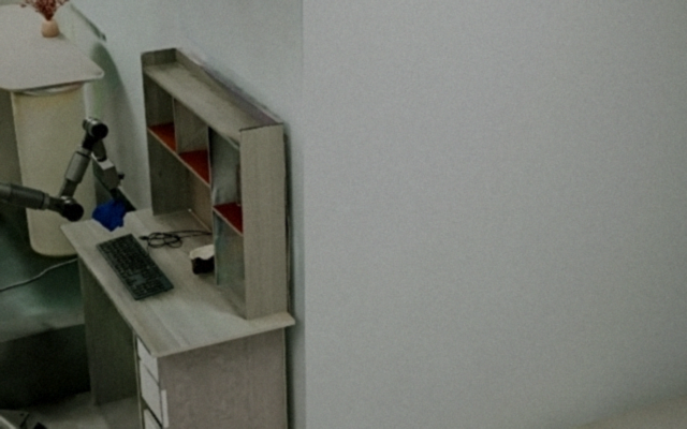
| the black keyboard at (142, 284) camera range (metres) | 3.98 |
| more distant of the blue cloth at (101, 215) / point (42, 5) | point (42, 5) |
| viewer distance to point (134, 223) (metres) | 4.46 |
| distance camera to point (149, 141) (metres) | 4.41 |
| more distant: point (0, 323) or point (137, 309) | point (0, 323) |
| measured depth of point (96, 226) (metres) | 4.44 |
